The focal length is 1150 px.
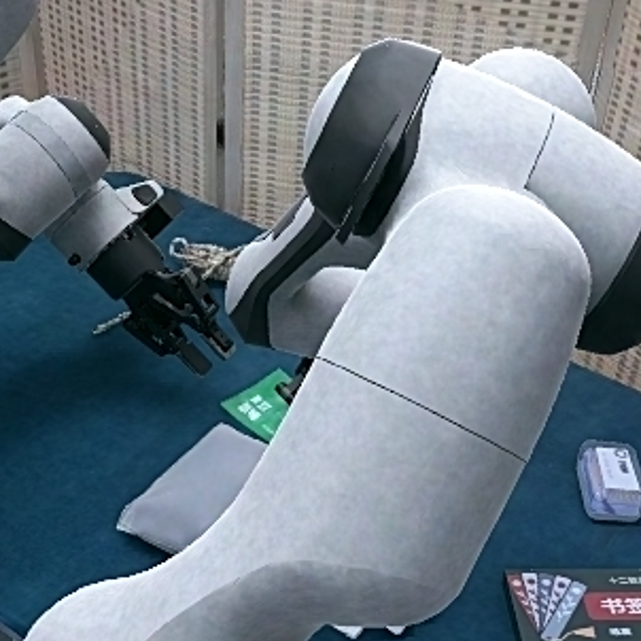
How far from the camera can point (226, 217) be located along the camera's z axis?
1.64 metres

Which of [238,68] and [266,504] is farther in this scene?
[238,68]

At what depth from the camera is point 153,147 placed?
176.8 centimetres

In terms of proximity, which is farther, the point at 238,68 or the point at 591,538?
the point at 238,68

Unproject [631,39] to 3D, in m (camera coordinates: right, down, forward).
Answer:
(0.374, -0.335, 1.428)

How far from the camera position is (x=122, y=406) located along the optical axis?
1.29m

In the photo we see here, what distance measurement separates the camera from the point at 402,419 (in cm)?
48.3

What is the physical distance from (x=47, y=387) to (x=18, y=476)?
152 mm

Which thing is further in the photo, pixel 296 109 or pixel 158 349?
pixel 296 109

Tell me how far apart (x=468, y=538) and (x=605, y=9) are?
3.625 ft

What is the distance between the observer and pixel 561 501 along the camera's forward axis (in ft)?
3.92

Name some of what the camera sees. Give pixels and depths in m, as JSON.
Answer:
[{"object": "clear plastic case", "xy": [614, 482], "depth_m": 1.174}]

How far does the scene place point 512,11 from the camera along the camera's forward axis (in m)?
1.48

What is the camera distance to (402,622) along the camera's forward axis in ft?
1.66

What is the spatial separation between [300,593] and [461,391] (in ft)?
0.36

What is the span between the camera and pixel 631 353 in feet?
5.05

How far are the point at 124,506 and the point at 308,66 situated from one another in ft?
2.26

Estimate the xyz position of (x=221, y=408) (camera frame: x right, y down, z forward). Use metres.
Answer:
(-0.112, 0.100, 1.293)
